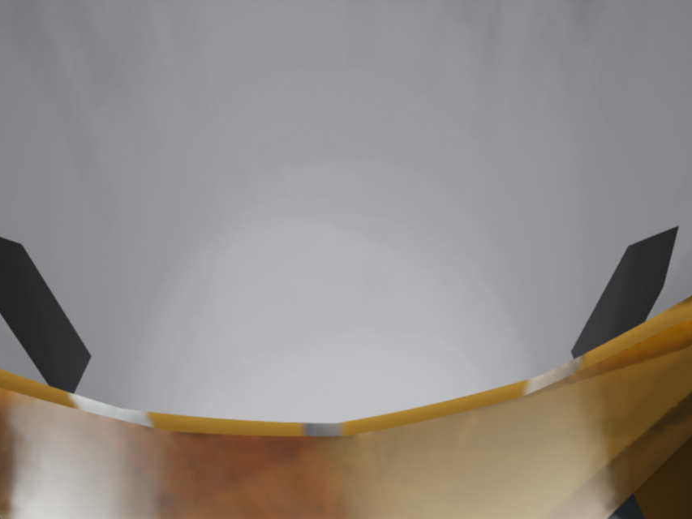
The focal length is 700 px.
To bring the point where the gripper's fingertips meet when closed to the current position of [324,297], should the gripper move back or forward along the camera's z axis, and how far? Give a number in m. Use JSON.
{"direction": "forward", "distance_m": 0.039}

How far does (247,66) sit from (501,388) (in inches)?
3.00

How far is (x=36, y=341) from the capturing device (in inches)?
3.06

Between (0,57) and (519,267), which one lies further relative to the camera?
(519,267)

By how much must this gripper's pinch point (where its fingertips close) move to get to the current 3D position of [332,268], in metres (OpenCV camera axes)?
(0.000, -0.004, 0.031)

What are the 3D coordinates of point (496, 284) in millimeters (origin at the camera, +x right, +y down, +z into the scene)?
(23, 4, 108)

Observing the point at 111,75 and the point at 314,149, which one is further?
the point at 314,149

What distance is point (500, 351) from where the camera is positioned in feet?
0.39

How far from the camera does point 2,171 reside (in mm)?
69

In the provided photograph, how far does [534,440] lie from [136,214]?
0.08 meters

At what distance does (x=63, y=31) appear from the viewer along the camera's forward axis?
0.229 feet

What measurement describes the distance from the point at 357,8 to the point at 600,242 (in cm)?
3.9

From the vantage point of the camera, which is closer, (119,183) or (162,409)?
(119,183)

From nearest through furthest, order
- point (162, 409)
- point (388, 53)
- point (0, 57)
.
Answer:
point (0, 57) → point (388, 53) → point (162, 409)

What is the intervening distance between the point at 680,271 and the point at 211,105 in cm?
5.8

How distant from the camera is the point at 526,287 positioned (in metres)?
0.10

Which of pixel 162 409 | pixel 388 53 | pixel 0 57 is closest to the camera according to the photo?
pixel 0 57

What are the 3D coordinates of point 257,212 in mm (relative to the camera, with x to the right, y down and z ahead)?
(-14, -7, 109)

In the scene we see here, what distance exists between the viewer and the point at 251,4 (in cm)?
8.0

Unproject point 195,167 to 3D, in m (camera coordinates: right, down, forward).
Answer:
(-0.020, -0.013, 0.096)

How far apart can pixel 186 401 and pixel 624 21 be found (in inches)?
3.90

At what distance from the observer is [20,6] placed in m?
0.07

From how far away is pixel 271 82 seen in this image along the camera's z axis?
0.295 feet

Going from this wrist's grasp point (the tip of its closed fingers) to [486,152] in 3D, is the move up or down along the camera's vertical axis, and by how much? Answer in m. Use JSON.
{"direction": "up", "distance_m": 0.019}

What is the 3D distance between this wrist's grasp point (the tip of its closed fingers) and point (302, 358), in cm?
5.9

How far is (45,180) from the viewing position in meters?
0.08
